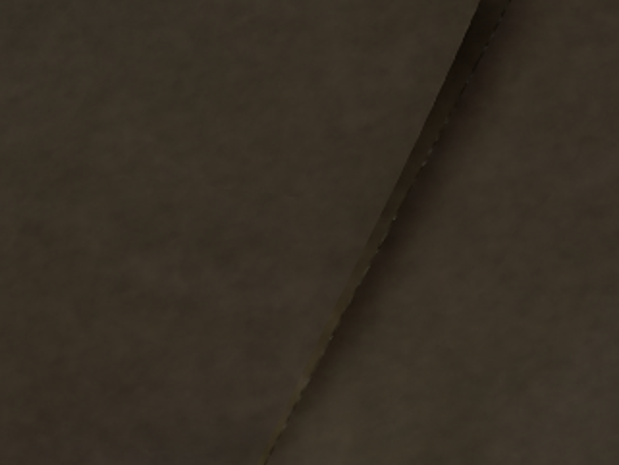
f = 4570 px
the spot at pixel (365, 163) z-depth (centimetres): 46.6
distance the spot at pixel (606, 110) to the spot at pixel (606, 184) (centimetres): 1.1
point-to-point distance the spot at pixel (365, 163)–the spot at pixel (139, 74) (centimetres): 3.2
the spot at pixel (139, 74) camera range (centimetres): 48.6
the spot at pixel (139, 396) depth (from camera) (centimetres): 45.4
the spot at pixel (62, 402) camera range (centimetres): 45.7
